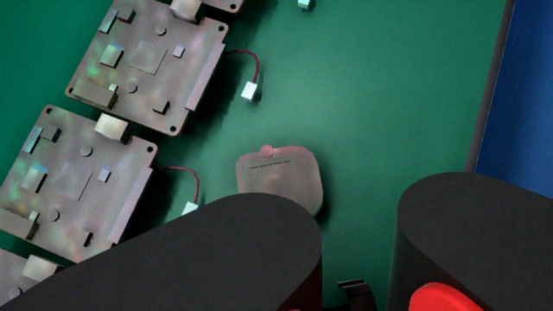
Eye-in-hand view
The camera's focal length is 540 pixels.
<question>How much distance separates the camera from the circuit board module at <147, 39>?</question>
<answer>~164 mm</answer>
<question>Which has more distance from the camera: the point at <414, 213> or the point at <143, 177>?</question>
<answer>the point at <143, 177></answer>
<question>Is the point at <112, 131> farther from the camera than the point at <62, 3>, or is it the other way around?</question>
<answer>the point at <62, 3></answer>
<question>Are the camera and the point at <499, 36> separated by more than 100 mm? Reply YES or NO.</question>
<answer>YES</answer>
<question>Quick one: depth of the point at <480, 253>?</question>
<answer>~88 mm</answer>
